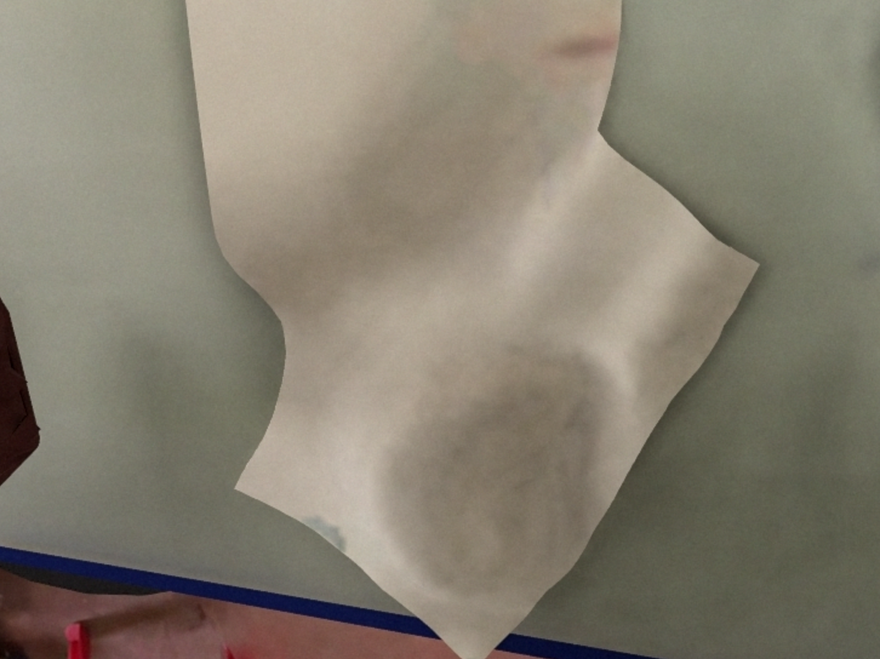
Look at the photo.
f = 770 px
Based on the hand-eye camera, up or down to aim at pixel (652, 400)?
down

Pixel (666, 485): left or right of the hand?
right

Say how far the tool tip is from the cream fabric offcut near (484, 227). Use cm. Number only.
3.0

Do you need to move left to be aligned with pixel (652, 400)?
No

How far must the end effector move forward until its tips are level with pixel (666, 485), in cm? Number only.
3.0

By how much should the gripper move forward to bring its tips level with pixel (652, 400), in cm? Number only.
2.3

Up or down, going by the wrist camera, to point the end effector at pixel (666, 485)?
down

